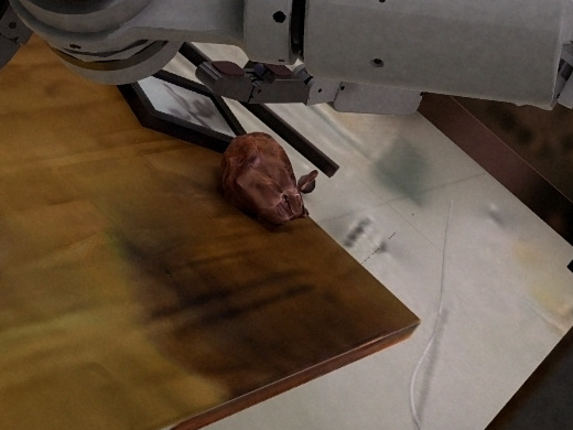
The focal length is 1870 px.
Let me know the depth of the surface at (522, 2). 0.92 metres
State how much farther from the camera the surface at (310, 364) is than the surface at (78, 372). 0.26 metres
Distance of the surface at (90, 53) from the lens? 1.01 metres
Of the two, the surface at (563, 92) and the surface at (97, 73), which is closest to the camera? the surface at (97, 73)
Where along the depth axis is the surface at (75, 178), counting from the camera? 1.67 metres
